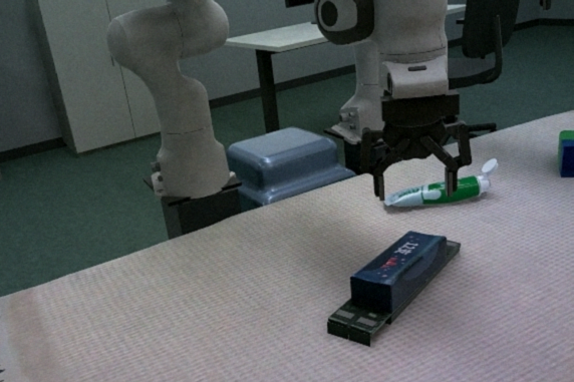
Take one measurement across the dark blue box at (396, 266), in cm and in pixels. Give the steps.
Real span ≈ 6.8 cm
Opposite edges: (382, 251), (417, 288)
Span in the image = √((417 − 382)² + (288 − 251)²) = 51 px
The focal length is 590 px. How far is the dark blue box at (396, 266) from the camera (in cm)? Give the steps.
Depth = focal length × real span ÷ span in the image = 590 × 6.8 ÷ 51 = 78.7 cm
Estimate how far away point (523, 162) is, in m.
1.179
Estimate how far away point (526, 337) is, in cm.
69.1
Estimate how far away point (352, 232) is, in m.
1.002
